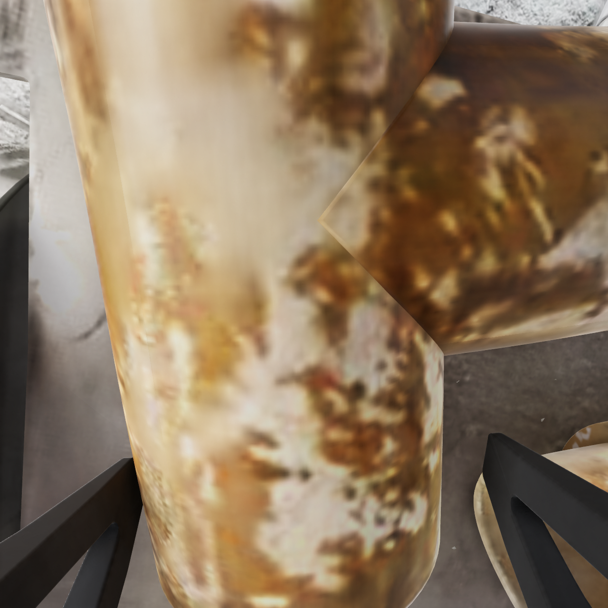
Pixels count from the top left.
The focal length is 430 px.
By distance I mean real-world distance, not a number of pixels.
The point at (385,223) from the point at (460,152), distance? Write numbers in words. two centimetres
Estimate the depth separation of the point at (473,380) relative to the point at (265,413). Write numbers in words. twelve centimetres
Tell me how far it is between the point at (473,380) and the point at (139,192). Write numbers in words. seventeen centimetres
